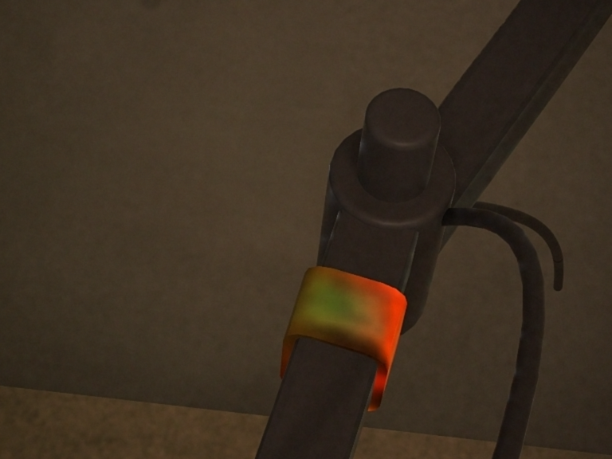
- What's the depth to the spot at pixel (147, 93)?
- 1.81m.
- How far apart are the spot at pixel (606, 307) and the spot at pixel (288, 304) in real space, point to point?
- 0.32m.
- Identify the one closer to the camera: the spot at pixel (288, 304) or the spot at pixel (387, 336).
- The spot at pixel (387, 336).
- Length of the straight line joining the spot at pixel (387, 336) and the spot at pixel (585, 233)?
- 1.42m.
